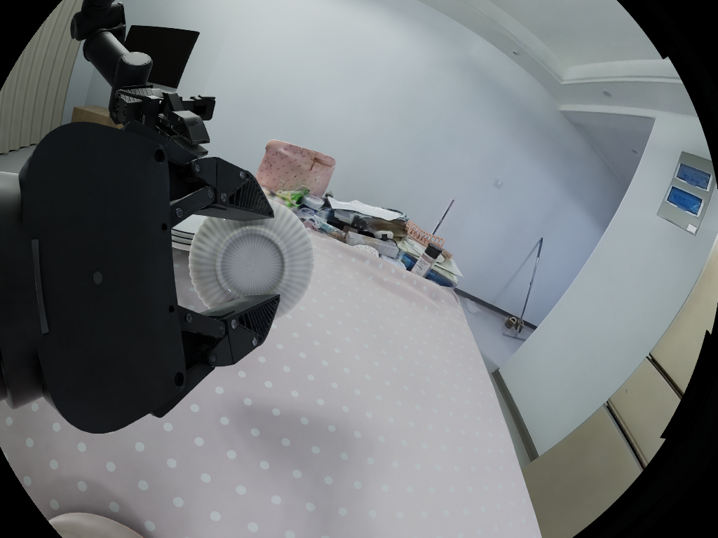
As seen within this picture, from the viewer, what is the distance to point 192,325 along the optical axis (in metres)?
0.093

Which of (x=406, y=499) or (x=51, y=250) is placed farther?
(x=406, y=499)

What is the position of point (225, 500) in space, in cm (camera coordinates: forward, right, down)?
(14.7, -10.7, 18.5)

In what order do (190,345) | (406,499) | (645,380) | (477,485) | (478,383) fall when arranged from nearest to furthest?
(190,345)
(406,499)
(477,485)
(478,383)
(645,380)

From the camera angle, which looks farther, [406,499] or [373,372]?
[373,372]

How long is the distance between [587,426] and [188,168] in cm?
134.4

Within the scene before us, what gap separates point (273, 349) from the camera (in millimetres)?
316

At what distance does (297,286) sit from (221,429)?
0.154 metres

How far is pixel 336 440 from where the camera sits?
25.0 cm

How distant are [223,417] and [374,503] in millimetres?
168

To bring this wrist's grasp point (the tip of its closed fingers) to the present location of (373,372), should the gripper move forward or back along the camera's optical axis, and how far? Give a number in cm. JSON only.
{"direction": "forward", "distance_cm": 17.2}

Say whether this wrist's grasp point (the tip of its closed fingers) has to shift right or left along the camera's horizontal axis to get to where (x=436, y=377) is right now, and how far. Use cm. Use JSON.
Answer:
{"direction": "right", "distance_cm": 19.6}

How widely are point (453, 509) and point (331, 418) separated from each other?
0.183 m

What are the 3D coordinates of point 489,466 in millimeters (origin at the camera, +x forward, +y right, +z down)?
(286, 183, 277)

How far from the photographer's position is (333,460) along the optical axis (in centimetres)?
22.7

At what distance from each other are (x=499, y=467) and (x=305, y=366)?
31.8 centimetres

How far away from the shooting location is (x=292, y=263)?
20.7cm

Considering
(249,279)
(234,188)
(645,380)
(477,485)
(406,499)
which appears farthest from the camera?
(645,380)

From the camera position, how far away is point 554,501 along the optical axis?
24.59 inches

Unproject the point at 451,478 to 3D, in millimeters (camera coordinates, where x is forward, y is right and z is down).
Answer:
(255, 113, 254)

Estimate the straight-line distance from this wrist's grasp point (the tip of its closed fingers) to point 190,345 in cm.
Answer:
9.8

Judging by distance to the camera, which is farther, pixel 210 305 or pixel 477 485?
pixel 477 485

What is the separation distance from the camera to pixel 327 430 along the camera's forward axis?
0.841 feet

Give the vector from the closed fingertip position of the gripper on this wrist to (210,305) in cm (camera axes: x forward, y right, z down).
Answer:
(0.5, -5.0, 3.2)

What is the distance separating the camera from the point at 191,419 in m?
0.193

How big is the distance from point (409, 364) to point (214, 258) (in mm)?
339

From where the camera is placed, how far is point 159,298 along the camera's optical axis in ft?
0.209
